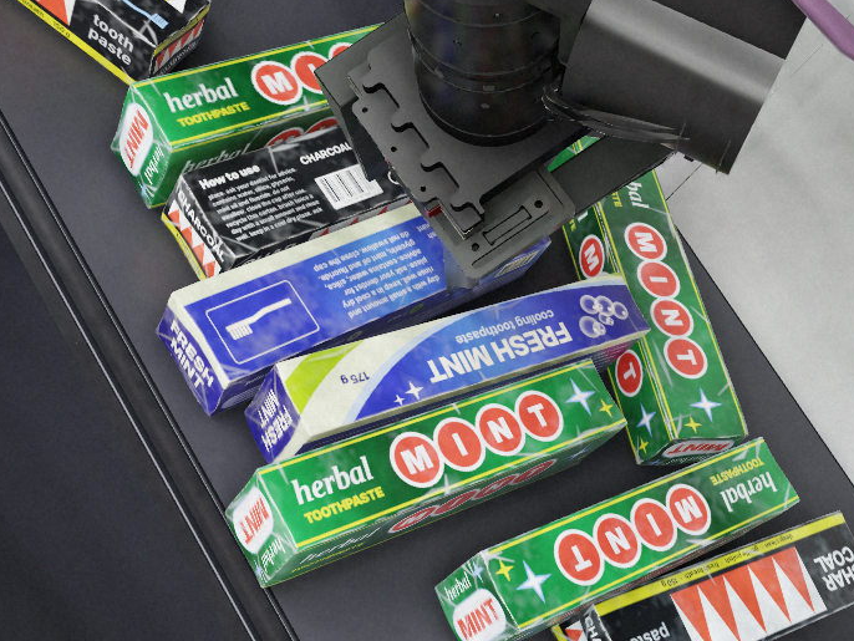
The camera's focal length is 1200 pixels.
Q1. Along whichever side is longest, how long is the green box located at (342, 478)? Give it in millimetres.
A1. 187 mm

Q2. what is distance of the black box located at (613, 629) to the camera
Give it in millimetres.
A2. 524 mm

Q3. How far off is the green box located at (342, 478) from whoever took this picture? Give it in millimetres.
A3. 489 mm

